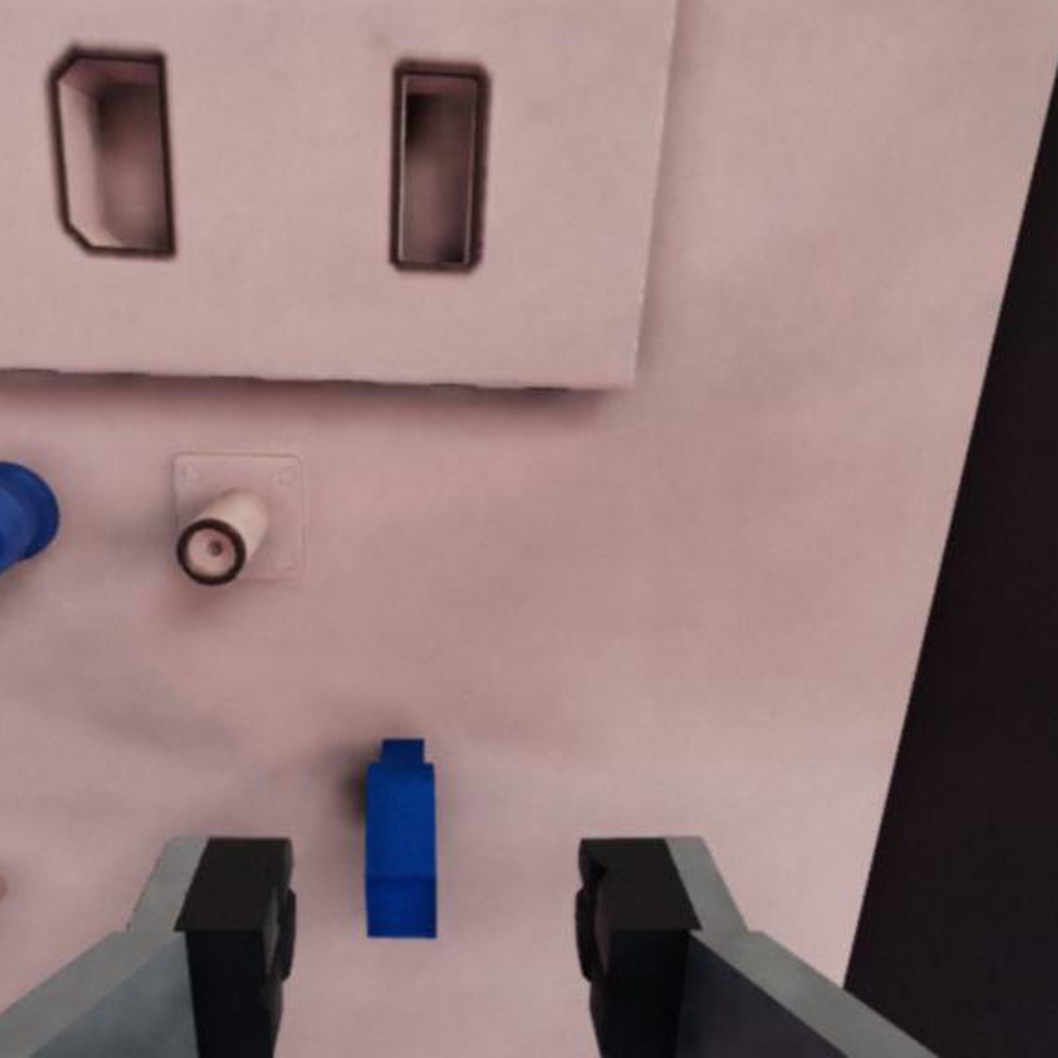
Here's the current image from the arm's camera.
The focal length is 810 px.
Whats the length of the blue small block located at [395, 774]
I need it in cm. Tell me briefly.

Around 2.8 cm long.

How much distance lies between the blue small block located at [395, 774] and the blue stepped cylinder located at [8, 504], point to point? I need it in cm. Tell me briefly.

6.2 cm or so.

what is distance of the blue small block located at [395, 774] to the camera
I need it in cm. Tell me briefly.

About 11.2 cm.

